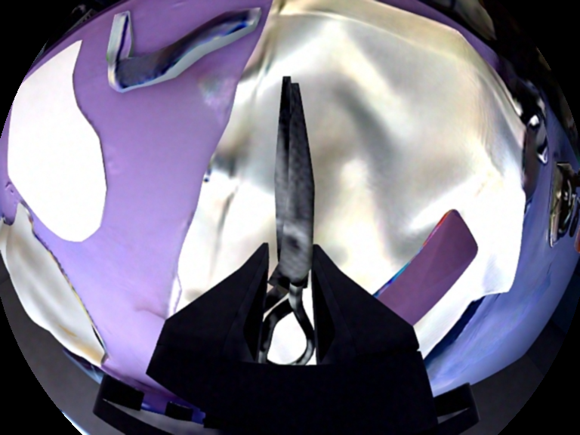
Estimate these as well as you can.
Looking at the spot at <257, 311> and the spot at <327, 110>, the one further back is the spot at <327, 110>.
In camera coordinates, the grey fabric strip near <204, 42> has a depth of 4 in.
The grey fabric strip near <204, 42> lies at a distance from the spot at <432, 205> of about 8 in.
